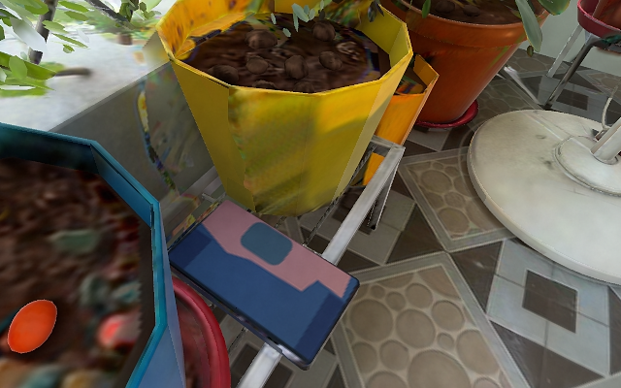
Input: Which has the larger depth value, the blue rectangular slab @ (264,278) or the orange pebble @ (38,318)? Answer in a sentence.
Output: The more distant is the blue rectangular slab.
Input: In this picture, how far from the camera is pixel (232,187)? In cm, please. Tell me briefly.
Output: About 35.3 cm from the camera.
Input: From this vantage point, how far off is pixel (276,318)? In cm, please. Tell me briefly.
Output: 27.6 cm from the camera.
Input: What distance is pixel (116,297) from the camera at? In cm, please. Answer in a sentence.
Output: The depth is 14.1 cm.
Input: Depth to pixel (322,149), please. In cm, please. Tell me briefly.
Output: Looks like 28.4 cm.
